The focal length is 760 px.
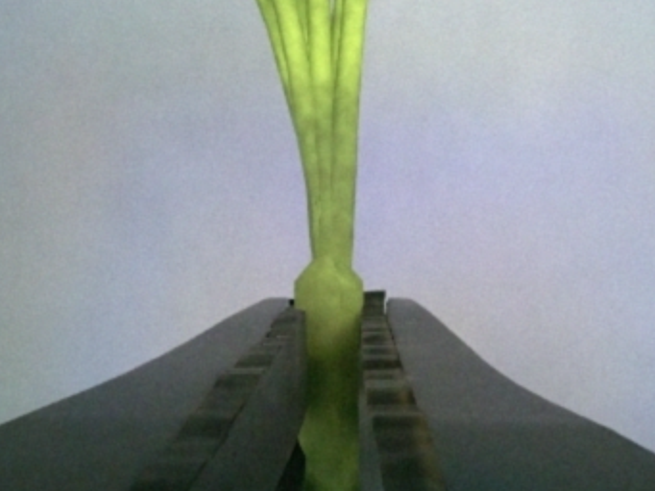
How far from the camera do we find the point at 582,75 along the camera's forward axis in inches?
13.64

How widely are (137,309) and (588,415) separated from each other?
0.745 feet

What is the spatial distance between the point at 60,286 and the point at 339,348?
32.5cm

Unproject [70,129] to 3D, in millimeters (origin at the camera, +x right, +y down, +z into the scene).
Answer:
(-119, -54, 361)

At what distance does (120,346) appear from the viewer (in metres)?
0.376

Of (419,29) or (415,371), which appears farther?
(419,29)

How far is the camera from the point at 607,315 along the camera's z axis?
36.3 cm

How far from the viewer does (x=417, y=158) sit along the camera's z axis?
356mm

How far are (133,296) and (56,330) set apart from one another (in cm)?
4.1

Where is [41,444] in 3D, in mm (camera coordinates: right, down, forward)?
(-14, 10, 39)

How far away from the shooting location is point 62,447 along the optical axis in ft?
0.127

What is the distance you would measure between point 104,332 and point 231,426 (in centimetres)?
35.2

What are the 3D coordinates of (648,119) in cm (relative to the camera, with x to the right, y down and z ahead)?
(15.0, -5.9, 34.8)

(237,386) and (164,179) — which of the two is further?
(164,179)

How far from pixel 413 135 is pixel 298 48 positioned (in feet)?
0.923

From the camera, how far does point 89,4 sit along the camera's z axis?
352 mm

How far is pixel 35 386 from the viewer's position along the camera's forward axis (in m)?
0.381

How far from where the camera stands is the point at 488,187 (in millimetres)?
356

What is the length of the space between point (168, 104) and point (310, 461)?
0.303 meters

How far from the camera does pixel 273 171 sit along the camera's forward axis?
360mm
